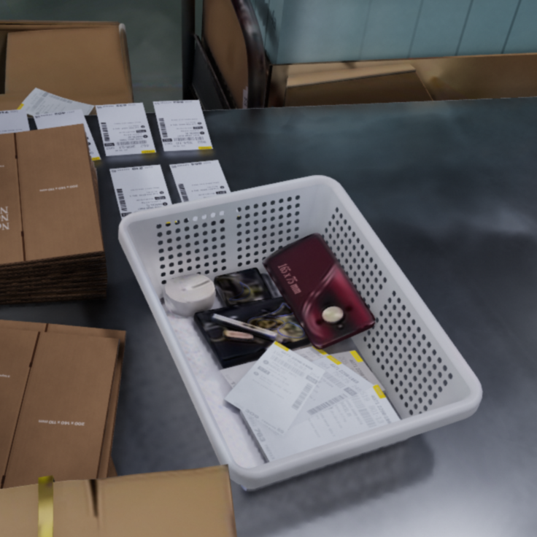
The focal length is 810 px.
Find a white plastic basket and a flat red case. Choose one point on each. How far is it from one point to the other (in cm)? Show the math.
White plastic basket: at (138, 234), depth ≈ 100.5 cm
Flat red case: at (316, 283), depth ≈ 106.6 cm
Offset across the image ≈ 23.0 cm
Depth offset = 106.6 - 100.5 = 6.1 cm
Straight-line distance = √(offset across the image² + depth offset²) = √(23.0² + 6.1²) = 23.8 cm
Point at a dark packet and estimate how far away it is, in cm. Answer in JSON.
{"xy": [237, 288], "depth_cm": 107.8}
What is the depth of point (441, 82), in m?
1.491
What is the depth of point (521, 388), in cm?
105.0
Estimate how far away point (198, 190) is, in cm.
122.0
